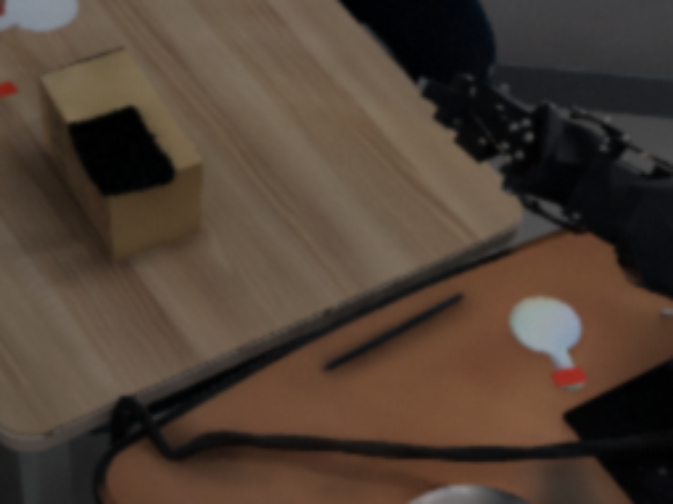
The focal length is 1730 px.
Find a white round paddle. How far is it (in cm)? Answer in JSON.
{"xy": [30, 9], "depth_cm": 169.2}
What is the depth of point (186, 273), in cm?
170.6
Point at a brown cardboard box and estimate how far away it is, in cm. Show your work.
Position in the image: (151, 215)
Edge pixels: (68, 64), (177, 239)
Apparent size = √((177 − 68)² + (239 − 64)²) = 206 px
Actual size ≈ 20.4 cm
Distance = focal length × actual size / apparent size = 1730 × 20.4 / 206 = 171.3 cm
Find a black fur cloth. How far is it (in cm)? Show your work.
Position in the image: (120, 146)
Edge pixels: (82, 164), (156, 142)
Apparent size = √((156 − 82)² + (164 − 142)²) = 77 px
Actual size ≈ 7.4 cm
Distance = focal length × actual size / apparent size = 1730 × 7.4 / 77 = 166.3 cm
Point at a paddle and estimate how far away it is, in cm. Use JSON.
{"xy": [531, 331], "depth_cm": 169.4}
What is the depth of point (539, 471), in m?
1.60
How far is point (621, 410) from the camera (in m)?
1.64
